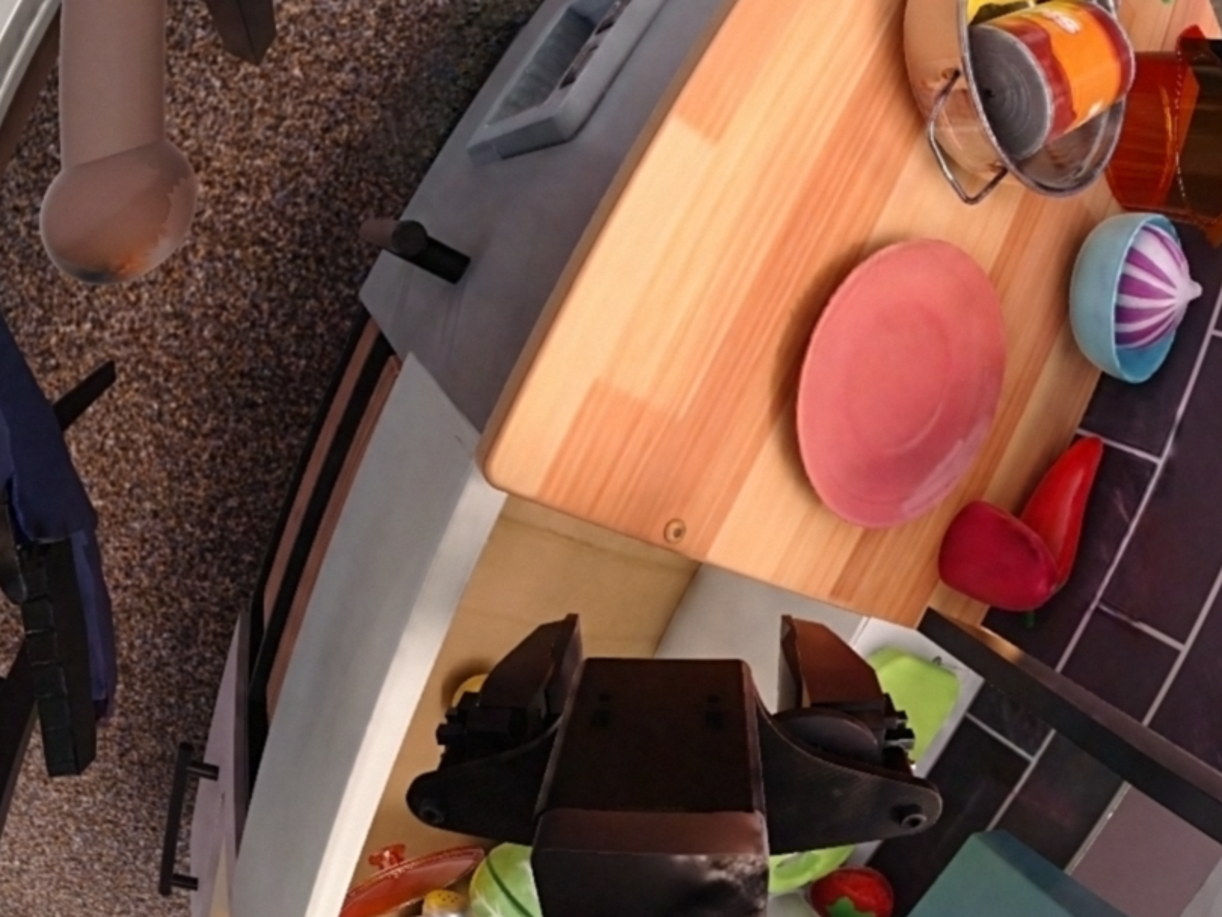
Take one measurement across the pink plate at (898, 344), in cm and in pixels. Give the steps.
Physical size ≈ 9.7 cm
Edge pixels: (853, 524), (947, 243)
Apparent size = √((947 − 853)² + (524 − 243)²) = 296 px
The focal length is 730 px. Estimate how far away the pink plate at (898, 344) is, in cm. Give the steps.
Distance = focal length × physical size ÷ apparent size = 730 × 9.7 ÷ 296 = 23.9 cm
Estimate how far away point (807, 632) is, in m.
0.170
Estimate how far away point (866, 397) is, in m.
0.229
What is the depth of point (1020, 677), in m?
0.250
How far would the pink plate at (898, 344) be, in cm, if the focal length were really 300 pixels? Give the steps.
Distance = focal length × physical size ÷ apparent size = 300 × 9.7 ÷ 296 = 9.8 cm
